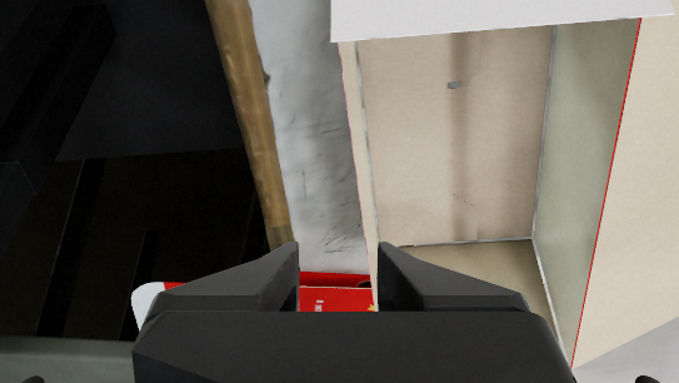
farther from camera: the spot at pixel (608,247) or the spot at pixel (465,144)?
A) the spot at pixel (608,247)
B) the spot at pixel (465,144)
Answer:
B
farther from camera: the spot at pixel (592,332) or the spot at pixel (279,302)?
A) the spot at pixel (592,332)
B) the spot at pixel (279,302)
Answer:
A
farther from camera: the spot at pixel (424,372) or the spot at pixel (50,51)?
A) the spot at pixel (424,372)
B) the spot at pixel (50,51)
Answer:
B
How far into the scene is the spot at pixel (59,140), counting from the camera?
A) 43.2 cm
B) 22.6 cm
C) 82.6 cm
Answer:
C
